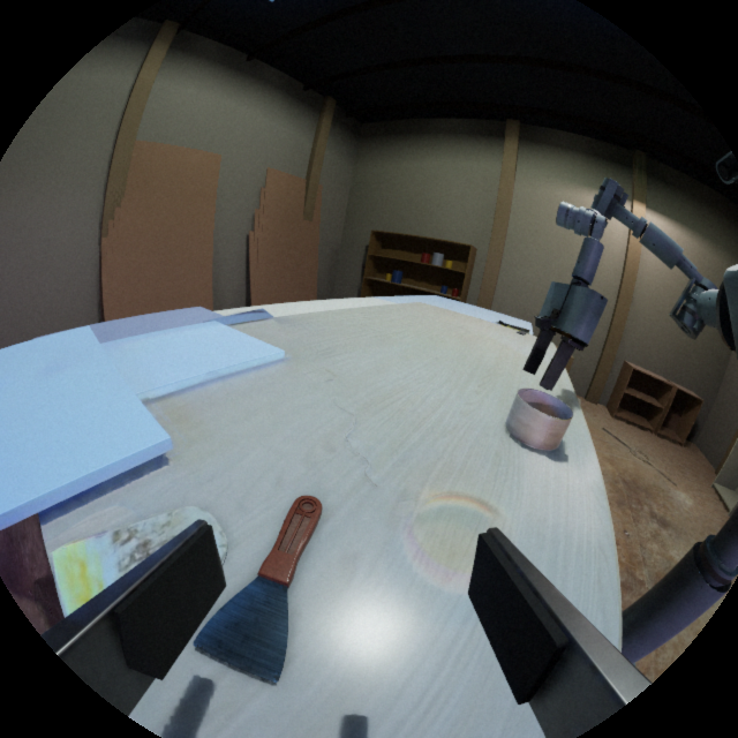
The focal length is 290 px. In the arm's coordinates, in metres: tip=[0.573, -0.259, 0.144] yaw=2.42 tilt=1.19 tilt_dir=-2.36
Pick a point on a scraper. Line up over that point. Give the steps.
Scraper: at (262, 631)
Where the gripper would land: (323, 652)
Gap right in the image: about -0.042 m
Gap up in the image: about 0.007 m
Image right, in the arm's axes = (cos(yaw), sin(yaw)) = (cos(2.42), sin(2.42)) = (-0.751, 0.661)
Image up, in the arm's axes = (-sin(yaw), cos(yaw)) = (-0.661, -0.751)
Move = gap right * image right + gap up * image up = -0.042 * (-0.751, 0.661) + 0.007 * (-0.661, -0.751) = (0.027, -0.033) m
Goal = tip + move = (0.573, -0.259) + (0.027, -0.033) = (0.600, -0.292) m
Length of the move = sqrt(0.027^2 + (-0.033)^2) = 0.043 m
Already lined up (within 0.02 m)? 0.043 >= 0.02, so no
